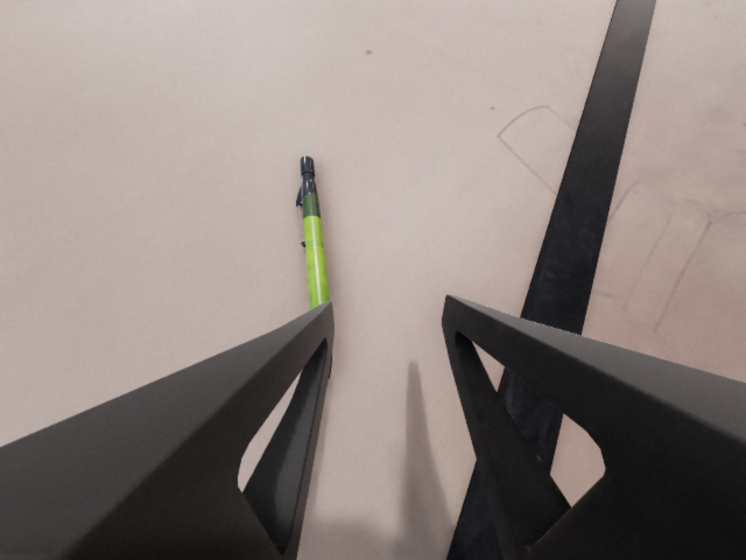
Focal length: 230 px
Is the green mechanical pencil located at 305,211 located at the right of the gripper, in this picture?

No

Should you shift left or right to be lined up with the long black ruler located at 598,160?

Confirmed: right.

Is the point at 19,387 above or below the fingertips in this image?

In the image, the point at 19,387 is below the fingertips.

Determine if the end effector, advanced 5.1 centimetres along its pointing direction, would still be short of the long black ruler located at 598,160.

Yes

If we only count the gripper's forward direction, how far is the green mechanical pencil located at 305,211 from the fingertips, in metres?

That'd be 0.075 metres.

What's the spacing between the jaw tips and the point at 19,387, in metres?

It measures 0.219 metres.

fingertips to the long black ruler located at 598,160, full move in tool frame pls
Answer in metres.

Shift 0.152 metres right, 0.053 metres up and 0.105 metres forward.

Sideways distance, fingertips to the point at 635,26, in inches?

About 8.9 inches right.

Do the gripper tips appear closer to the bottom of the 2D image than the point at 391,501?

No.

